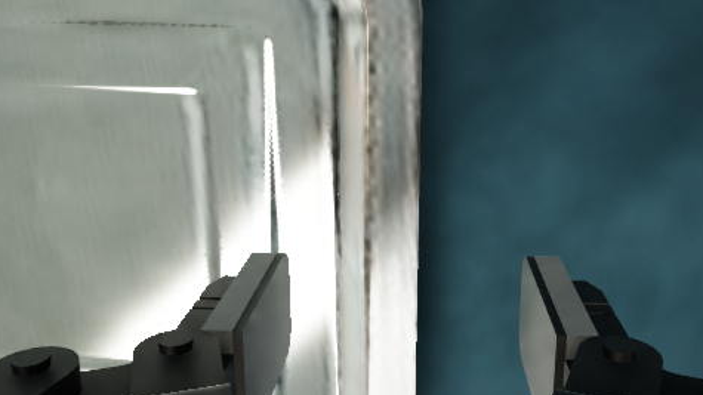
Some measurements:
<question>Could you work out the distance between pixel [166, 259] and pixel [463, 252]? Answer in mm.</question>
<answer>Approx. 79mm.</answer>
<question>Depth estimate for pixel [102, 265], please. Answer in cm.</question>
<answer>Approx. 20.9cm.</answer>
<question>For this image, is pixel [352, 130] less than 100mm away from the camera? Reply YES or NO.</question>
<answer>NO.</answer>
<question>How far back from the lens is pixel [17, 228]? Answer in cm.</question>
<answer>Approx. 21.0cm.</answer>
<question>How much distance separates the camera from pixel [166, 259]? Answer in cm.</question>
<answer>Approx. 20.5cm.</answer>
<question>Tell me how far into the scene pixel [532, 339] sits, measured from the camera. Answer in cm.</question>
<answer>Approx. 13.9cm.</answer>
